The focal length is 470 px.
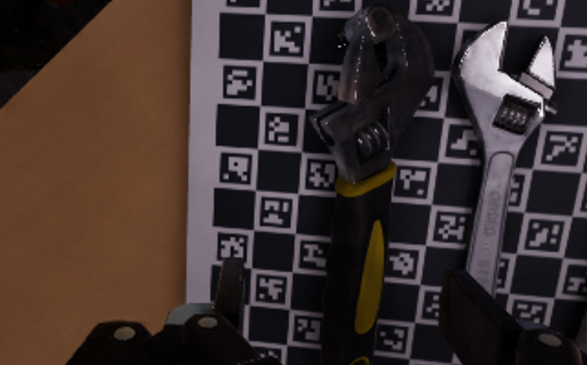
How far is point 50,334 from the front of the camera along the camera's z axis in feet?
0.91

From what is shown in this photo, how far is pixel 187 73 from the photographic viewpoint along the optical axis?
22.6 centimetres

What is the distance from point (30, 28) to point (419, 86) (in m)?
0.26

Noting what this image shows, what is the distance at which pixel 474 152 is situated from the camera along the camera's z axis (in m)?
0.21

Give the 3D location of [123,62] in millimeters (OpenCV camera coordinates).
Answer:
(-85, -60, 227)

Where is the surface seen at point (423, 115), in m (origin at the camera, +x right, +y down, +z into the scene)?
(0.056, -0.030, 0.211)

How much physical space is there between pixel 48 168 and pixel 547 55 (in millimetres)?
243

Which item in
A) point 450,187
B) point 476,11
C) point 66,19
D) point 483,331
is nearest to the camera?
point 483,331

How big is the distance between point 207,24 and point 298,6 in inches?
1.59

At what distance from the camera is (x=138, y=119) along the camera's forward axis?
0.770 feet

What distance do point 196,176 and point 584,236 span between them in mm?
176

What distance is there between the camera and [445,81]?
0.21m

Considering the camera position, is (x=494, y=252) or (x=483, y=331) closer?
(x=483, y=331)

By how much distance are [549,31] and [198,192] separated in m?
0.17

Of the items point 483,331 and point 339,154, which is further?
point 339,154

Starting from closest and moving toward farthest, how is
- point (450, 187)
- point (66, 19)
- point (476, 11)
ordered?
point (476, 11)
point (450, 187)
point (66, 19)

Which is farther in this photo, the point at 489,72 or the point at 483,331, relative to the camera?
the point at 489,72

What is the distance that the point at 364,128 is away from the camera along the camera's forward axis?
0.19 meters

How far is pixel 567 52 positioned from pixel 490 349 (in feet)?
0.44

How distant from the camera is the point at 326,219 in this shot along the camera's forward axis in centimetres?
22.6

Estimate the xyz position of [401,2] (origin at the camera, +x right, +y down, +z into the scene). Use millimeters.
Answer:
(45, -75, 197)

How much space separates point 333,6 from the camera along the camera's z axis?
0.20 meters

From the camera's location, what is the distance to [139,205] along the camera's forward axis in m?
0.25
